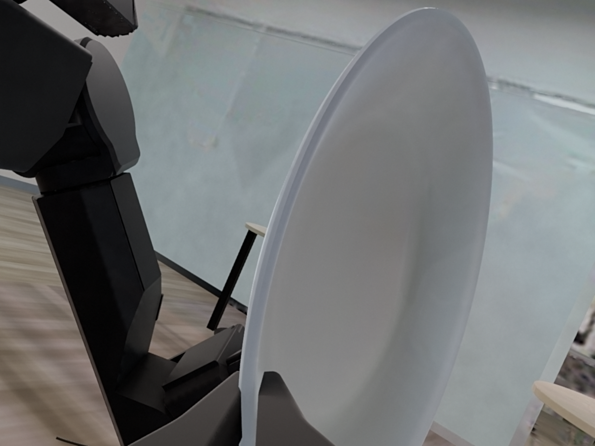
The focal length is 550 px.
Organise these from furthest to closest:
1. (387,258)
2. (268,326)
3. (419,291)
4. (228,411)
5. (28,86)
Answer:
(28,86) > (419,291) > (387,258) > (268,326) > (228,411)

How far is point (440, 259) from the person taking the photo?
220 mm

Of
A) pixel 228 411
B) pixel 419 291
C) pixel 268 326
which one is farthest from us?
pixel 419 291

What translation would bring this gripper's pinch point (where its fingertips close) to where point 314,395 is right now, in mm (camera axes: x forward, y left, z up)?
(45, -14, -14)

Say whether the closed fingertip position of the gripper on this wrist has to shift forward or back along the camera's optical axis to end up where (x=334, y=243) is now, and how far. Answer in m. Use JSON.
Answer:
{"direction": "forward", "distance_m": 0.037}

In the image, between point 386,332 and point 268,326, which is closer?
point 268,326

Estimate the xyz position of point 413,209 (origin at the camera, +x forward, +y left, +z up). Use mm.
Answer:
(203, -43, 5)

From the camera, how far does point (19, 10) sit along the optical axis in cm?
36.5

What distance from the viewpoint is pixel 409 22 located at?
126 mm

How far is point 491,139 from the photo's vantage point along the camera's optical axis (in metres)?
0.205

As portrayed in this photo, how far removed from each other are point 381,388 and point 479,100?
10.9 centimetres

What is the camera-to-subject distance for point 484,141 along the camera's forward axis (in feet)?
0.668

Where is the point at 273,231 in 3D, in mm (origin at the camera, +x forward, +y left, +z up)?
(98, 4, -2)

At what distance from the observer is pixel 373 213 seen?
6.85 inches

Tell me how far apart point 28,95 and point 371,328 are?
13.49 inches

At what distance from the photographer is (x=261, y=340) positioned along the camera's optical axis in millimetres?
129

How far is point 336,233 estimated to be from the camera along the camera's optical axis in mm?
156

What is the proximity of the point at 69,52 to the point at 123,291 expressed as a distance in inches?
9.43

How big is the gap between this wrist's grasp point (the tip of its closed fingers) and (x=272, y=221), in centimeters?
4.3

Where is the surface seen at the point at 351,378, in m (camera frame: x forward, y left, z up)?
(0.185, -0.018, -0.053)

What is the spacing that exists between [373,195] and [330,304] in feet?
0.121

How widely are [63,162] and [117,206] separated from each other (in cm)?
6.6

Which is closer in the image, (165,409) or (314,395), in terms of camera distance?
(314,395)

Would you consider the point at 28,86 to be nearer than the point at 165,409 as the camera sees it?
Yes

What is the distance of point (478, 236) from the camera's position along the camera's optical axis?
22.4 cm

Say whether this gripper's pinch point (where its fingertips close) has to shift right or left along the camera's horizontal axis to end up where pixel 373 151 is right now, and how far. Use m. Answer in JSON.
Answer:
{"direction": "right", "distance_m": 0.032}
